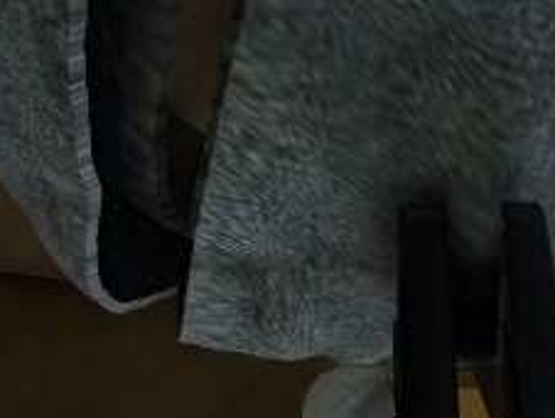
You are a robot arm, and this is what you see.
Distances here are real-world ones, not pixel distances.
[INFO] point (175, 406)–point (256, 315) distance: 10.1 inches
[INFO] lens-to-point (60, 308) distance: 16.4 inches
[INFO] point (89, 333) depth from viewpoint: 15.9 inches
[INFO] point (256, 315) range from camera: 5.6 inches
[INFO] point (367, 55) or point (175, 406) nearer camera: point (367, 55)
